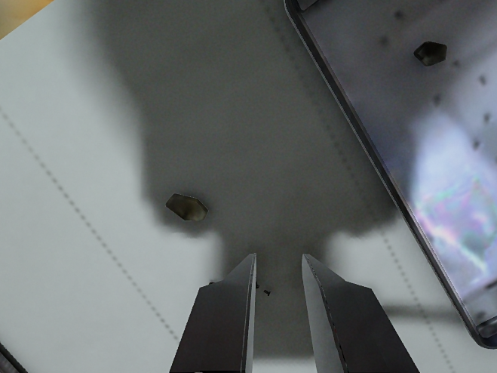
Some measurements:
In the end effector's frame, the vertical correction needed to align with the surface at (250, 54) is 6.6 centimetres up.
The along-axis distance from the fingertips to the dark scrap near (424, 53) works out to 1.4 centimetres.
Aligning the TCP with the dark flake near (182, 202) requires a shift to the left.
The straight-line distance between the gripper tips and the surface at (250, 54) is 7.0 centimetres.
